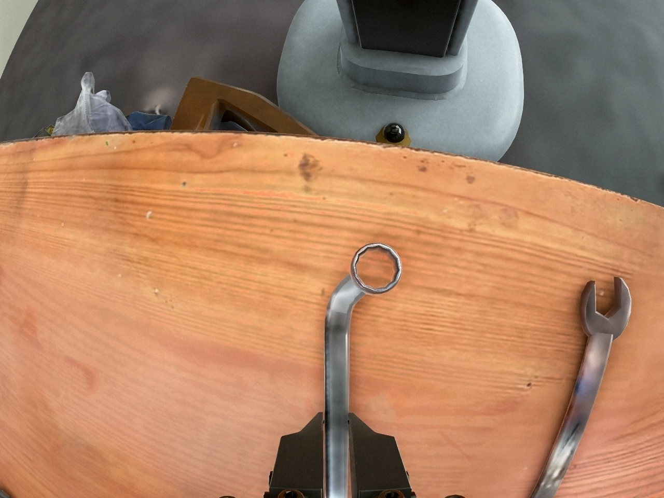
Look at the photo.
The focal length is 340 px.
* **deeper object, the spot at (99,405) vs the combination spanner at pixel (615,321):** spot at (99,405)
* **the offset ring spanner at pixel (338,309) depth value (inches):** 4.7
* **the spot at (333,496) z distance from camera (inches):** 4.6
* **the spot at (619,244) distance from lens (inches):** 4.8
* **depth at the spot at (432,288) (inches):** 5.3
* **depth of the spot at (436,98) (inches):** 23.3
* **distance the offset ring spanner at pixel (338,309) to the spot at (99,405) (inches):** 6.3
